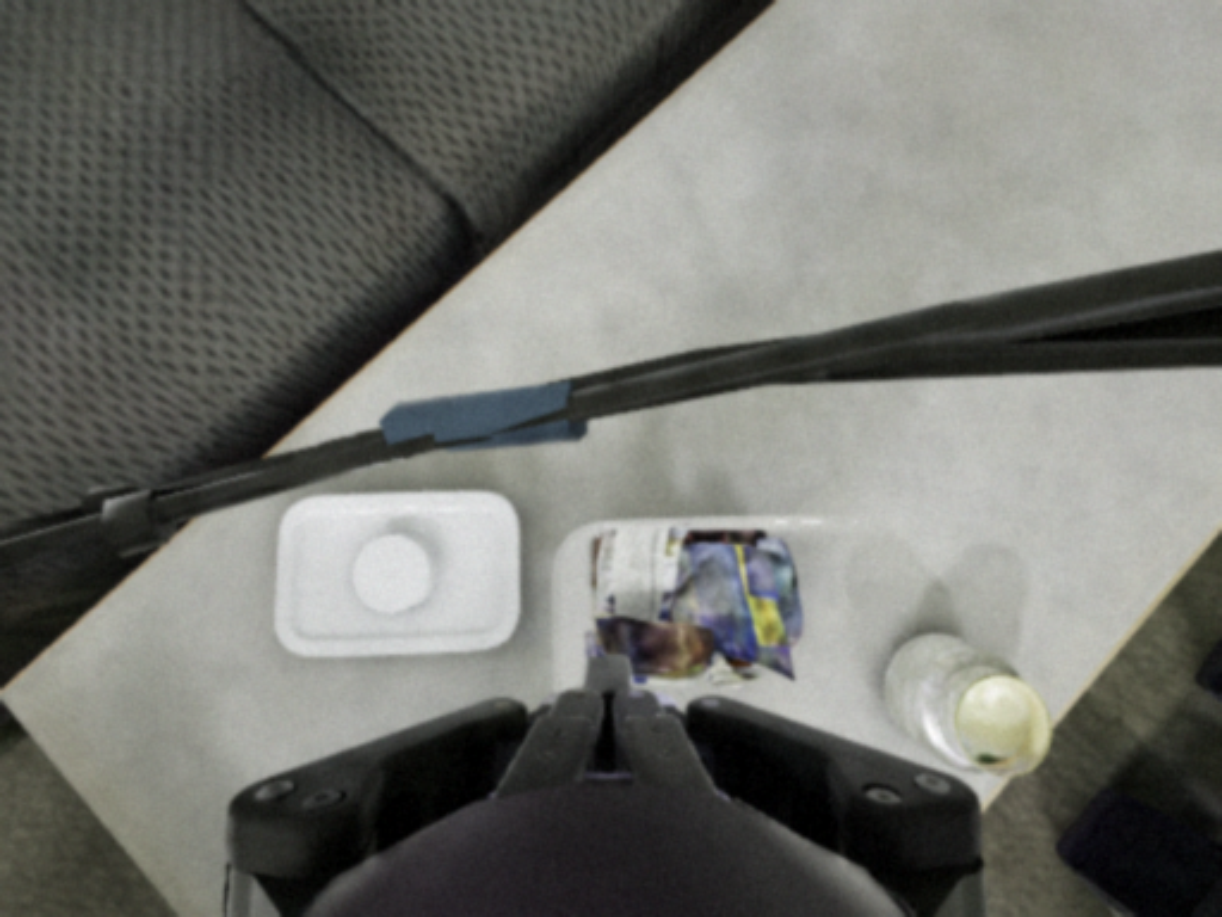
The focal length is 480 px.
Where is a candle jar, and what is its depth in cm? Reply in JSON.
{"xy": [1015, 736], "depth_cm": 30.5}
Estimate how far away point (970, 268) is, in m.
0.39
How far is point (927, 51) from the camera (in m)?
0.41
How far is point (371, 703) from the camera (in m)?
0.35
